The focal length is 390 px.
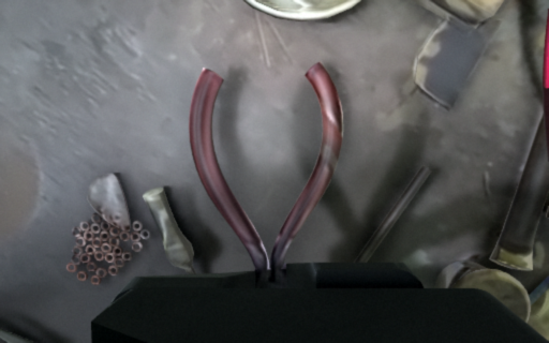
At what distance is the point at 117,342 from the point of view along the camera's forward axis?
0.061 m

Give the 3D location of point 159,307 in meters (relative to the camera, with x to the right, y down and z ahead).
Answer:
(-0.020, 0.023, 0.067)

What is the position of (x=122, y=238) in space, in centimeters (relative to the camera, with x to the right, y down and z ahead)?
(-6.6, 2.9, 17.1)

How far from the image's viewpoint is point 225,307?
0.067m

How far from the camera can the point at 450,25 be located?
15.9 centimetres

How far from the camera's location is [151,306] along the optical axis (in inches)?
2.63

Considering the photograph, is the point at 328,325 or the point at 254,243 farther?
the point at 254,243

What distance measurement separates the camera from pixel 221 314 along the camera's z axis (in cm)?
6.5

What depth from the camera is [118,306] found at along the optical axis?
66mm

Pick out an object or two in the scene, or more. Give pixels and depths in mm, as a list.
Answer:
- long rod (362, 255): 170 mm
- red handled pointed pliers (331, 144): 133 mm

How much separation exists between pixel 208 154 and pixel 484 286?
116mm

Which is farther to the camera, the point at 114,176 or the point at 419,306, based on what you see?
the point at 114,176

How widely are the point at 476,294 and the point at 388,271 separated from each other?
15mm

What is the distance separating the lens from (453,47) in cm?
16.1

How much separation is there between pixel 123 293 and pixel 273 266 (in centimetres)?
7.6

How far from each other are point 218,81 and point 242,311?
85 mm

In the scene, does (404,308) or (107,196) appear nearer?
(404,308)

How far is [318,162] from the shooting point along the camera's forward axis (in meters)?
0.136
